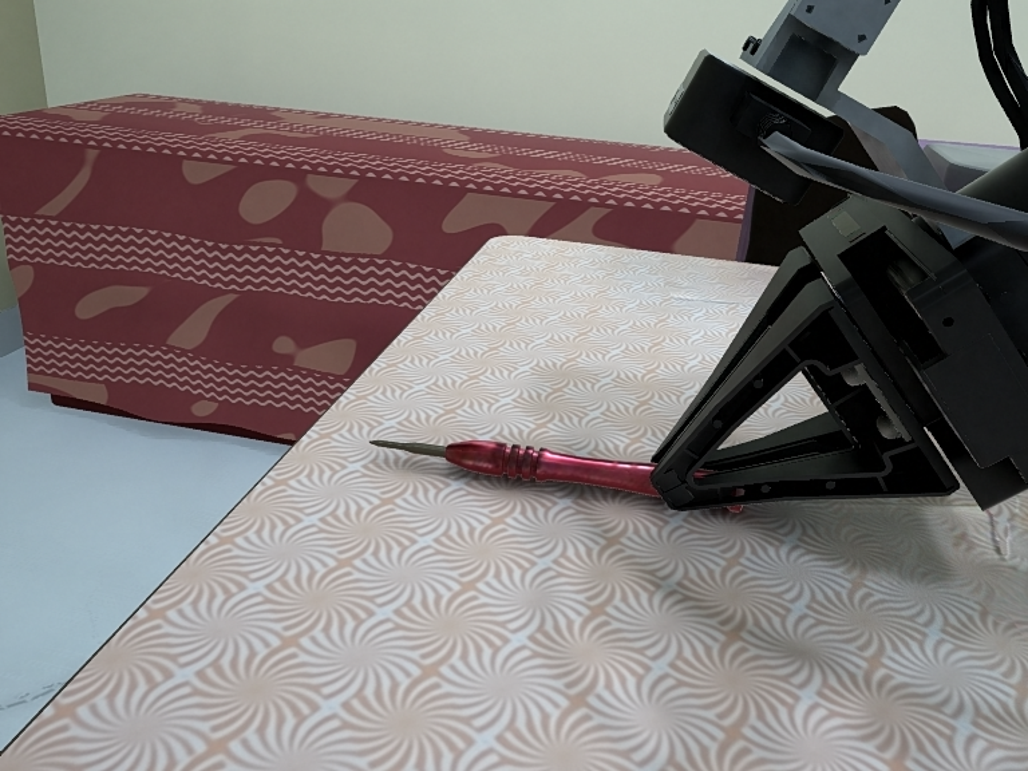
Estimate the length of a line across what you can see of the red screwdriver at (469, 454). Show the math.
True span ≈ 9.1 cm
Edges: (369, 442), (648, 478)
Span in pixels = sqrt((648 - 369)^2 + (478 - 442)^2) = 281 px
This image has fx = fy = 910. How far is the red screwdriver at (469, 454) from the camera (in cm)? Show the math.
Distance = focal length * true span / span in pixels = 910 * 9.1 / 281 = 29.5 cm
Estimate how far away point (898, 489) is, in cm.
25.6
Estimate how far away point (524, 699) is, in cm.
20.4
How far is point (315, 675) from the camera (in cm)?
20.7
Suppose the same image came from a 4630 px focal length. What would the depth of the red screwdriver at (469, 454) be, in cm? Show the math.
Distance = focal length * true span / span in pixels = 4630 * 9.1 / 281 = 149.9 cm
